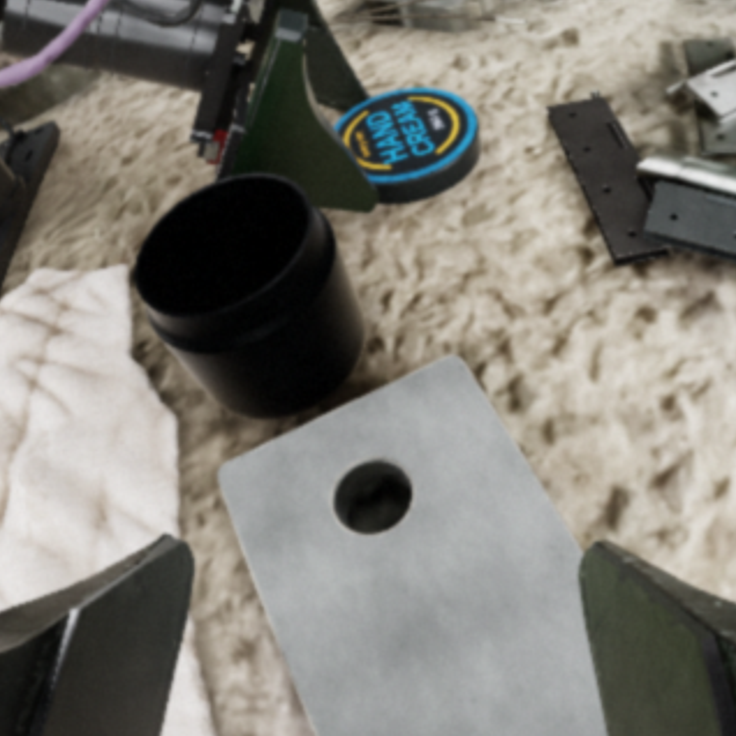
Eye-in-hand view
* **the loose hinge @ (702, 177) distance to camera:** 12 inches
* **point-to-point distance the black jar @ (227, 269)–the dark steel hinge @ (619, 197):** 8 inches
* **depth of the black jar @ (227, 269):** 13 inches
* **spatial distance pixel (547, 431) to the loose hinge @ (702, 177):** 6 inches
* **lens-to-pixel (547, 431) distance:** 10 inches
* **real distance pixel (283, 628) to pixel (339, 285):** 5 inches
